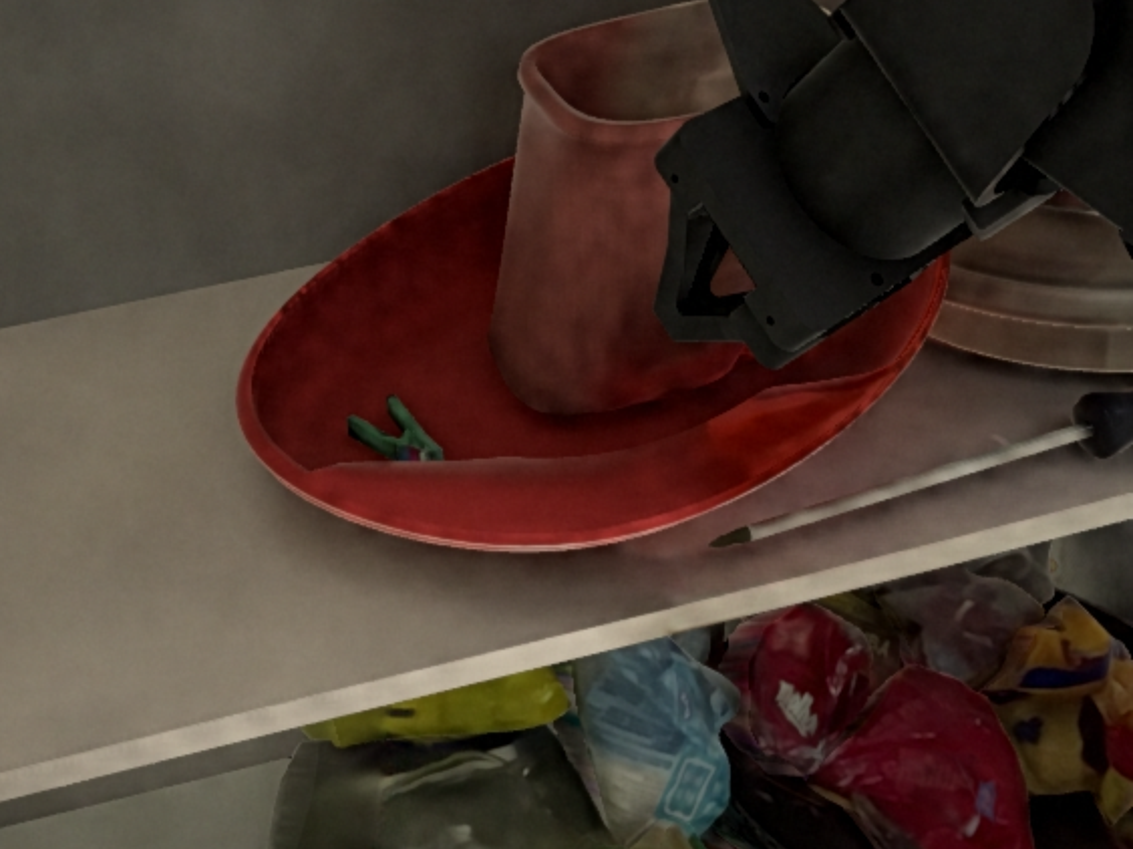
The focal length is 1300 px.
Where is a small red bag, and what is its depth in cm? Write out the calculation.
Position in the image: (801, 685)
Endpoints: (738, 749), (837, 615)
Span in the image = √((837 - 738)² + (749 - 615)²) = 167 px
True span ≈ 10.6 cm
Distance from the camera = focal length · true span / span in the image = 1300 · 10.6 / 167 = 82.5 cm
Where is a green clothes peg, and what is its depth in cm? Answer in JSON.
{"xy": [421, 451], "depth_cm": 54.3}
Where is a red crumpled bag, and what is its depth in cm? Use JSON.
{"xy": [924, 801], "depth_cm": 74.0}
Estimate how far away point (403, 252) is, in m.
0.681
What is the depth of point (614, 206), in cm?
51.1
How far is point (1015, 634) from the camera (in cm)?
83.2
